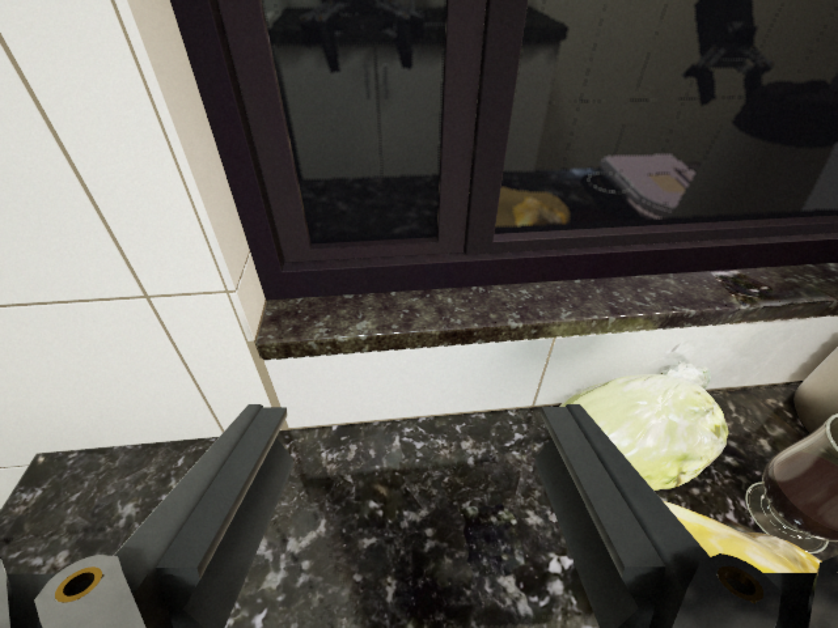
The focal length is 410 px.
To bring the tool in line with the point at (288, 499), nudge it left.
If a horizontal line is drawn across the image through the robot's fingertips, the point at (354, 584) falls below it.
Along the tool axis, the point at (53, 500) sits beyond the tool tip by 17 cm.
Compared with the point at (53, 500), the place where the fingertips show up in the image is higher.
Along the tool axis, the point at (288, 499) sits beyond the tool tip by 18 cm.
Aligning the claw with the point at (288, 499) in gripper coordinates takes 12 cm left and 21 cm down.
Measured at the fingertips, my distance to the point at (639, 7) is 31 cm.
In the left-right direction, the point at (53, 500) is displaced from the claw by 33 cm left.
